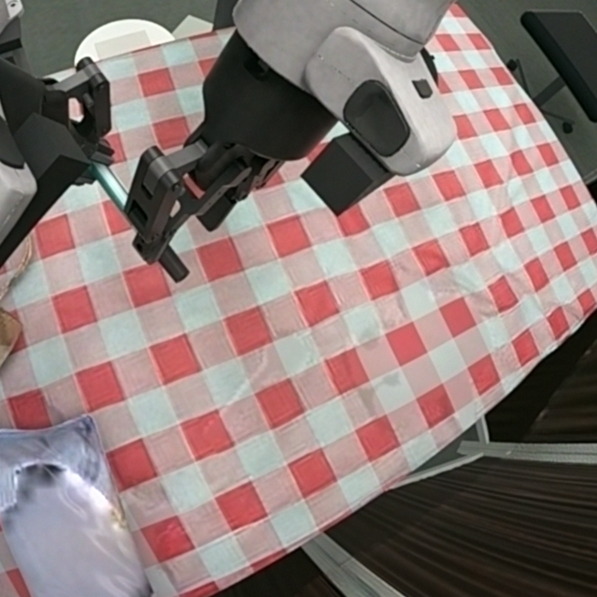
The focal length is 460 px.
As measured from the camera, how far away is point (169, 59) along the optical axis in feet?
1.679

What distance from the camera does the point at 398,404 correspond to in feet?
1.606

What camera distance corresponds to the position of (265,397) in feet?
1.493

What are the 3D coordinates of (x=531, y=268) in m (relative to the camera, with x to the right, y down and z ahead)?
(0.329, -0.036, 0.585)

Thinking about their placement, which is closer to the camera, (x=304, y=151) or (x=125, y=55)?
(x=304, y=151)

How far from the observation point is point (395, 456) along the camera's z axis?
475 millimetres

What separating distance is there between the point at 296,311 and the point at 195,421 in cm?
15.5

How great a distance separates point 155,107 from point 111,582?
0.505 meters

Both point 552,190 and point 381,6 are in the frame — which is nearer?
point 381,6

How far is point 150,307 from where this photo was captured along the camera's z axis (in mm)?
444

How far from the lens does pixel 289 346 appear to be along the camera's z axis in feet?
1.552

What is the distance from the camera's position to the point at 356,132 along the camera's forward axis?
18.5 cm

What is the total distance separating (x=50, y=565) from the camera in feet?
1.038

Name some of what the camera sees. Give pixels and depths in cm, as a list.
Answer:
- shiny lavender package [67, 462]: 34.7 cm

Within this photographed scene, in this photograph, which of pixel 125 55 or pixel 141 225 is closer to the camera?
pixel 141 225

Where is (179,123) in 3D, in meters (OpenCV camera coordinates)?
(-0.143, -0.203, 0.496)

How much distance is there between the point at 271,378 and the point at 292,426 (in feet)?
0.177

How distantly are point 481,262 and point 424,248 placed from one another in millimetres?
89
